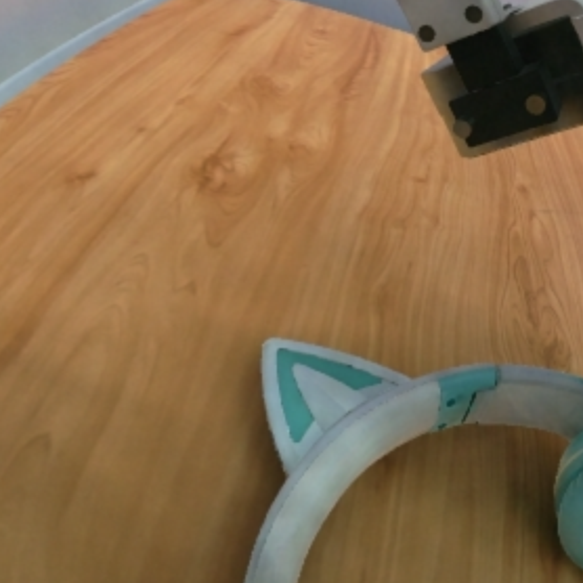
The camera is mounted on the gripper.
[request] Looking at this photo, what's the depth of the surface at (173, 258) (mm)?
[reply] 237 mm.
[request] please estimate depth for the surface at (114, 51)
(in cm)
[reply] 37.5 cm.
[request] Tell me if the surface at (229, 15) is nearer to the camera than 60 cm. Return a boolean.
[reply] True
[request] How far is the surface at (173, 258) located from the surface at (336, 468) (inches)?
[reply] 4.9 in.
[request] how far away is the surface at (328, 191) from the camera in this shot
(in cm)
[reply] 29.5 cm.
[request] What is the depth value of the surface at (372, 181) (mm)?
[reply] 312 mm.
